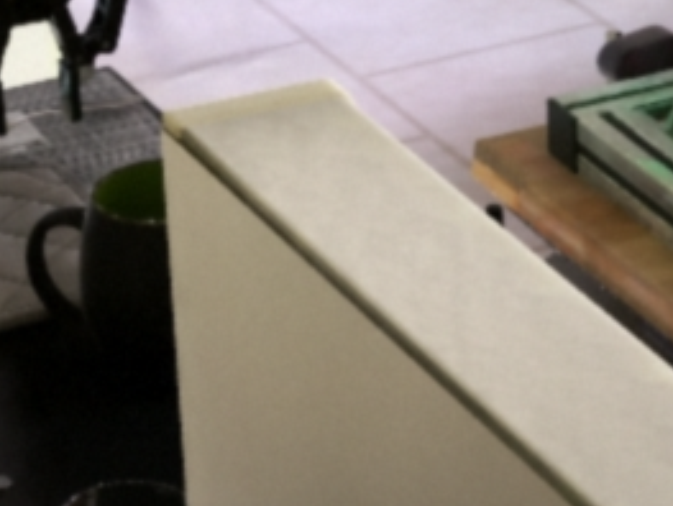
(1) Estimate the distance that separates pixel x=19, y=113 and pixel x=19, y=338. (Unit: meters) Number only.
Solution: 0.32
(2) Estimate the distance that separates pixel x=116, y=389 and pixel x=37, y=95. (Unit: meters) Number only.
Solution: 0.43
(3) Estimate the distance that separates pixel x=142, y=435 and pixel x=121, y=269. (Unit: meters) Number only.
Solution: 0.09
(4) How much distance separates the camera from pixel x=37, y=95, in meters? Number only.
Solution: 2.82
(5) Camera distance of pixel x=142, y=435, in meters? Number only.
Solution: 2.39
